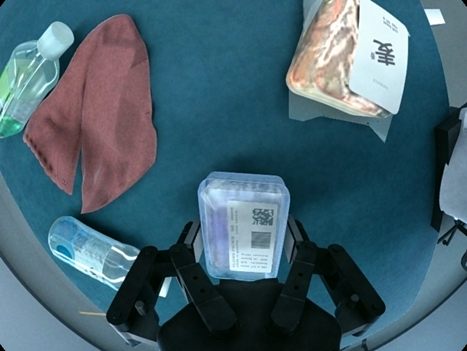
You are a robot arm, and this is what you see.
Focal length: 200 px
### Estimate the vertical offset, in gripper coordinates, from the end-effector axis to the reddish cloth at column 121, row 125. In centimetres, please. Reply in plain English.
The up/down offset of the reddish cloth at column 121, row 125 from the tool axis, in the tool frame, is 8.2 cm up.

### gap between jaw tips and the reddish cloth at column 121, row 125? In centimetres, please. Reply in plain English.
The reddish cloth at column 121, row 125 is located 12.9 cm from the end effector's fingertips.

